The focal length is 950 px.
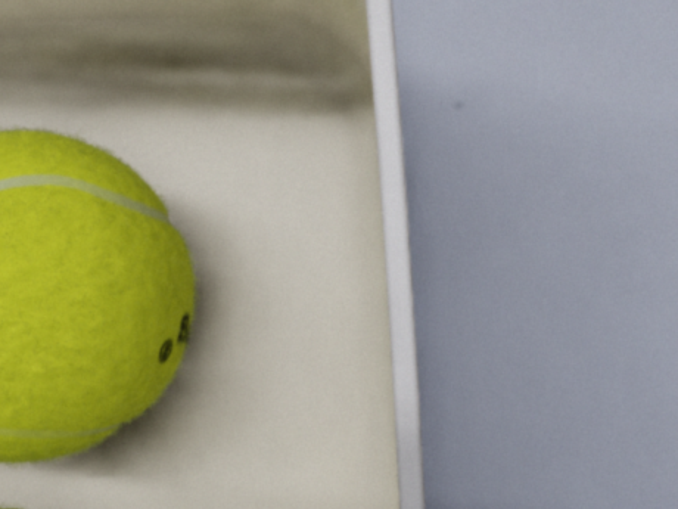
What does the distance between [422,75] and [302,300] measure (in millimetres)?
63

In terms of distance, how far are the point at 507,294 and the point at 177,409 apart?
83 mm

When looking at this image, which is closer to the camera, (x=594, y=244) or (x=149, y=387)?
(x=149, y=387)

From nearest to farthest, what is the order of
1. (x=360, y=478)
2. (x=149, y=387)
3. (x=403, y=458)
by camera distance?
(x=403, y=458)
(x=149, y=387)
(x=360, y=478)

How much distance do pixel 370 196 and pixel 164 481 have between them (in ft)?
0.27

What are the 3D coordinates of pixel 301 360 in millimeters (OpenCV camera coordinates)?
(-9, 25, 223)

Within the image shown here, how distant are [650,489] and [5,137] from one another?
16.2cm

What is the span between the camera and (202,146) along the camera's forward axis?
0.23m

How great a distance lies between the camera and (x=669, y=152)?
226 mm

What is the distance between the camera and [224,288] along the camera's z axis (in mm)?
227

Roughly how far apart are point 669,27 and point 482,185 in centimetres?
5.9

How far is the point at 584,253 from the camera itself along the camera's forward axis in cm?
22.7

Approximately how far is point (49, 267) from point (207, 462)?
0.247ft

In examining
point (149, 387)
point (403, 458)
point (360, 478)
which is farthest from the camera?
point (360, 478)

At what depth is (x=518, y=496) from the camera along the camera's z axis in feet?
0.74

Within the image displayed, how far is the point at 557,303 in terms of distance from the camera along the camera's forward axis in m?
0.23

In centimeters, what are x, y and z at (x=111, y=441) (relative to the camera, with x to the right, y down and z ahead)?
(-5.3, 4.4, 22.7)

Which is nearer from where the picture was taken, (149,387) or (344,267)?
(149,387)

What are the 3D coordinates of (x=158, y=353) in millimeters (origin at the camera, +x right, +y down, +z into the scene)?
(-34, 19, 184)

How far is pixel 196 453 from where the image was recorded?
0.22 meters

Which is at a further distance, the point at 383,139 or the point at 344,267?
the point at 344,267

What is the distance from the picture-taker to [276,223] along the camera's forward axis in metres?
0.23

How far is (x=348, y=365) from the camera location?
222 mm
